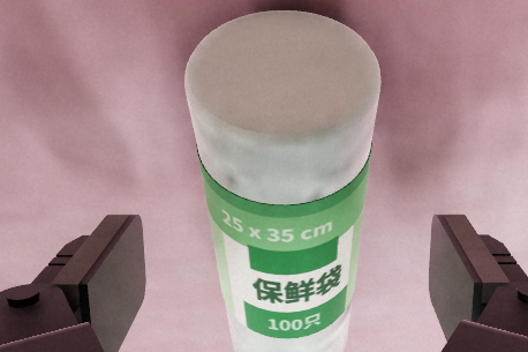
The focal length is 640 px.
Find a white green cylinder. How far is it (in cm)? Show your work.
Position in the image: (307, 210)
Endpoints: (208, 215), (366, 186)
Size in the image = sqrt((366 - 208)**2 + (215 - 186)**2) = 161 px
Actual size ~ 3.2 cm
Depth = focal length * actual size / size in the image = 640 * 3.2 / 161 = 12.7 cm
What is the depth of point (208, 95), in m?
0.108
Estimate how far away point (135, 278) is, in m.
0.144
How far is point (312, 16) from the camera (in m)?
0.123
